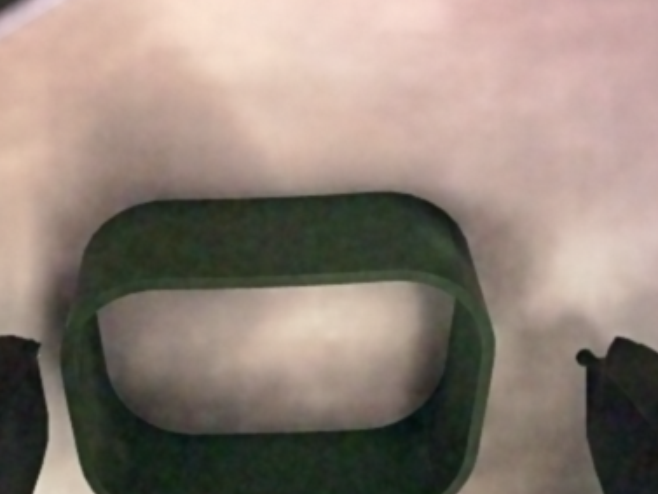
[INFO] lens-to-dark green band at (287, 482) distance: 149 millimeters
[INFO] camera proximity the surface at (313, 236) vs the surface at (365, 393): the surface at (313, 236)
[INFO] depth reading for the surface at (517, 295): 150 millimeters
